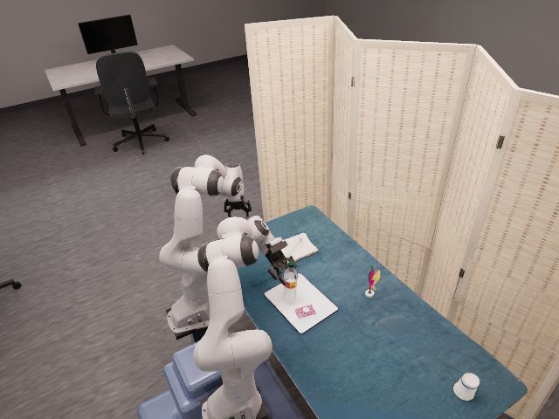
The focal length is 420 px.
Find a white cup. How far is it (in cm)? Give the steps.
Position in the image: (468, 388)
Edges: (461, 398), (471, 372)
Size in the image = √((471 − 461)² + (398 − 372)²) = 28 px
True size ≈ 10.5 cm
Depth = focal length × true size ÷ size in the image = 420 × 10.5 ÷ 28 = 157.5 cm
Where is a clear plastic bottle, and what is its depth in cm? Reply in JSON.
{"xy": [293, 278], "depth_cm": 186.8}
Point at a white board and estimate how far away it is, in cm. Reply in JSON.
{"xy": [301, 324], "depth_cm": 188.0}
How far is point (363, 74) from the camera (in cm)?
205.5
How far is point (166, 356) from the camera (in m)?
2.642
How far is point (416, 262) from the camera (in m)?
2.630
